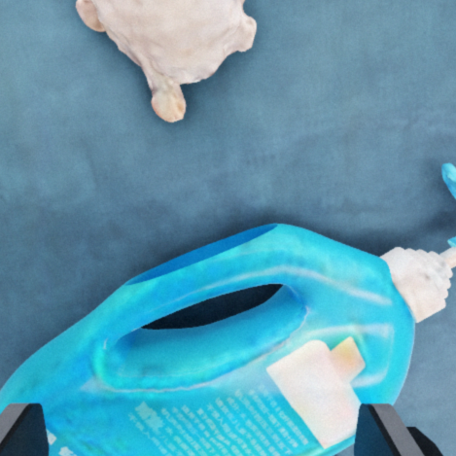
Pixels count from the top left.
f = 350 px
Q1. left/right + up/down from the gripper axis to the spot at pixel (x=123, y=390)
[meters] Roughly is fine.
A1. left by 0.04 / down by 0.04

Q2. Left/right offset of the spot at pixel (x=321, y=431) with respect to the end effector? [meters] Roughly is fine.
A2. right by 0.05

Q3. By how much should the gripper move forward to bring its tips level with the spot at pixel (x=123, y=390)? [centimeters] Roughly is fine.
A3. 5

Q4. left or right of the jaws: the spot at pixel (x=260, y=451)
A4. right

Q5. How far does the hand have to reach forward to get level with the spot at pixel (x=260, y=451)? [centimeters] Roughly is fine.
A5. 5

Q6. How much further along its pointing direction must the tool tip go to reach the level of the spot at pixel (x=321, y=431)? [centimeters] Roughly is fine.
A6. 5

